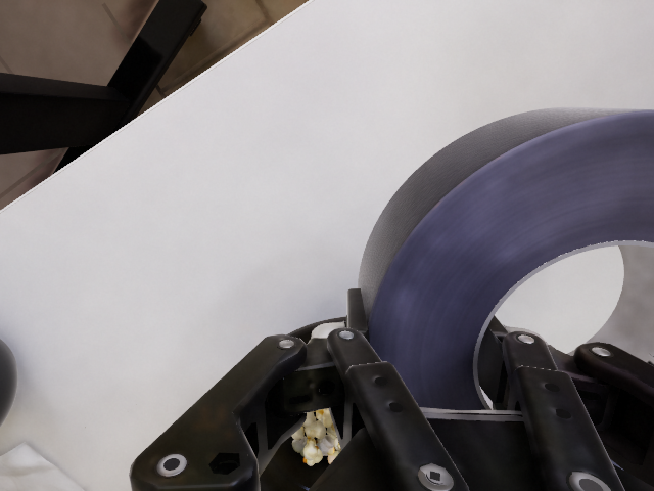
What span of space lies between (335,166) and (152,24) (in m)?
0.759

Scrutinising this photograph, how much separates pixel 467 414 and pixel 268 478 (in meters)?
0.242

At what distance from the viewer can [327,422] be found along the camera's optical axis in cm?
30.0

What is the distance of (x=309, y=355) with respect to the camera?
12.1 cm

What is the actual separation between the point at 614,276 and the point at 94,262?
1.216 feet

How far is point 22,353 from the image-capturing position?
31.5 centimetres

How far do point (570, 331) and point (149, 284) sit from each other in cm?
31.1

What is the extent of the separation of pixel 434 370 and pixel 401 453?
2.71 inches

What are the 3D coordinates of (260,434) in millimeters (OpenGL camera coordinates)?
(-17, -48, -100)

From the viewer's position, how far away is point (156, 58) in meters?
0.817

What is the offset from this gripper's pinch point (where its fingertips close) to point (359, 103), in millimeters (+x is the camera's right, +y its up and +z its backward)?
(-14, 116, -80)

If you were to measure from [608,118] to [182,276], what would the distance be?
0.263m

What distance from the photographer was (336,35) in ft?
0.779

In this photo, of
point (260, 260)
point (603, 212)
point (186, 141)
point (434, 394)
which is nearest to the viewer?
point (603, 212)

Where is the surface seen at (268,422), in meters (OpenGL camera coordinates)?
(-0.017, -0.052, -0.117)

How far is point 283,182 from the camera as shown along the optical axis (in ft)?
0.872

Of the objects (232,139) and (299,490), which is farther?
(299,490)

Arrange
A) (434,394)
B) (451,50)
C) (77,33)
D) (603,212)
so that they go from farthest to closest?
(77,33) → (451,50) → (434,394) → (603,212)

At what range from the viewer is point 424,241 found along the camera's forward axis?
0.121 meters

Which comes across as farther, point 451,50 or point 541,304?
point 541,304

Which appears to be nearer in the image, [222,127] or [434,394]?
[434,394]

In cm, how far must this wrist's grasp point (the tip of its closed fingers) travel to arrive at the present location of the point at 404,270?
5.0

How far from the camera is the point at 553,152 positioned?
0.365 ft

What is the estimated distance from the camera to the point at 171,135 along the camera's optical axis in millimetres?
259

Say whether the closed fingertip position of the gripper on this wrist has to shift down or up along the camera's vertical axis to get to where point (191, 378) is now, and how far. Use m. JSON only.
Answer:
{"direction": "down", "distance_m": 0.080}

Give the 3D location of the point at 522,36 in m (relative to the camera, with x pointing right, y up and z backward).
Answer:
(0.115, 0.122, -0.235)

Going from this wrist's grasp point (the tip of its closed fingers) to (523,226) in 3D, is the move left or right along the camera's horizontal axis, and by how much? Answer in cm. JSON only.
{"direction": "right", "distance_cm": 2.4}
